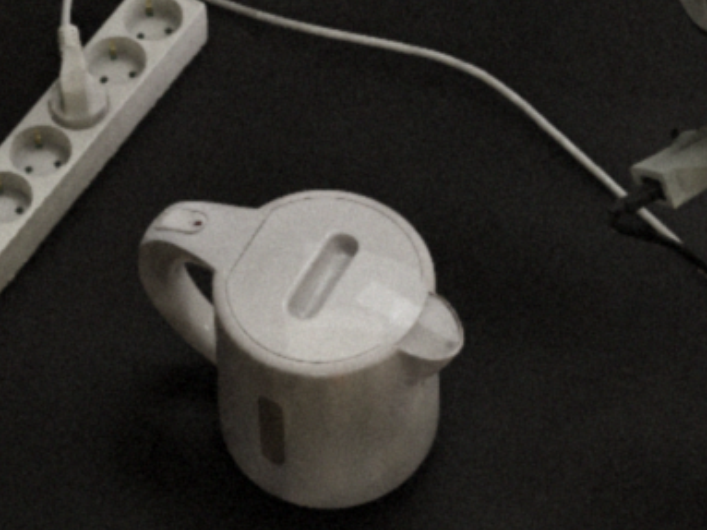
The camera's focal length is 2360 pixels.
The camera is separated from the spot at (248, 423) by 1.4 m.
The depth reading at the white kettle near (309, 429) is 1.3 m.
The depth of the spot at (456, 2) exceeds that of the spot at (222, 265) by 0.3 m.
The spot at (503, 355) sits 1.5 m from the camera.
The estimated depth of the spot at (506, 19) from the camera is 1.6 m.
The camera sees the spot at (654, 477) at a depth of 1.4 m.
